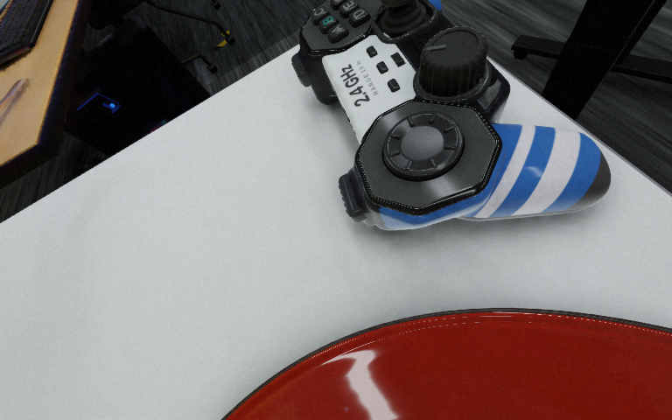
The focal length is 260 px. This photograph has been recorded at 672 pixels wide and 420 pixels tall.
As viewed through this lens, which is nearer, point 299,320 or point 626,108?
point 299,320

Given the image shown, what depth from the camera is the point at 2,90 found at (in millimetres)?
510

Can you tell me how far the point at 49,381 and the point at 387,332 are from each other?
18.8cm

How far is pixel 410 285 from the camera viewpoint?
0.107 metres

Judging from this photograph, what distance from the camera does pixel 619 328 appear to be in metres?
0.066

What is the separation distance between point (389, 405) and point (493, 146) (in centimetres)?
8.5

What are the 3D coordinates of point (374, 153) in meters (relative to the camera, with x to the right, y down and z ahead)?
(0.014, -0.021, 0.097)

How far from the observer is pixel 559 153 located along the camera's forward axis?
0.087m

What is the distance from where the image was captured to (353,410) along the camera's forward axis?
0.081 metres

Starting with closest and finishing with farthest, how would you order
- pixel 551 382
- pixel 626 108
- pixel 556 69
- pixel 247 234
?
pixel 551 382 → pixel 247 234 → pixel 556 69 → pixel 626 108

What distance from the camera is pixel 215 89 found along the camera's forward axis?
1.576m

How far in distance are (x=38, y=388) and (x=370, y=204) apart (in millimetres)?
204

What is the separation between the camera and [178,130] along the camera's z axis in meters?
0.203

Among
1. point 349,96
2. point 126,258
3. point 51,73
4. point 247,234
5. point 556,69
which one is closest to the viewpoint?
point 349,96

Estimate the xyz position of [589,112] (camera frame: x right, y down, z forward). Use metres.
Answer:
(0.816, -0.314, 0.850)

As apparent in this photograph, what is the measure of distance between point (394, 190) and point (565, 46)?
50.1 centimetres

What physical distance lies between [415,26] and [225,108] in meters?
0.143

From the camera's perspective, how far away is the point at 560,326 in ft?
0.230

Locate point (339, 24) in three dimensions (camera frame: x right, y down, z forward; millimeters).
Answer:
(1, -90, 128)

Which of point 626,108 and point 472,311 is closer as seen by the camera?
point 472,311

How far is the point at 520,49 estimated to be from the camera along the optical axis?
96.3 centimetres

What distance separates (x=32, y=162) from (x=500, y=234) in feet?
1.905

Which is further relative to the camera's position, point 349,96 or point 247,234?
point 247,234
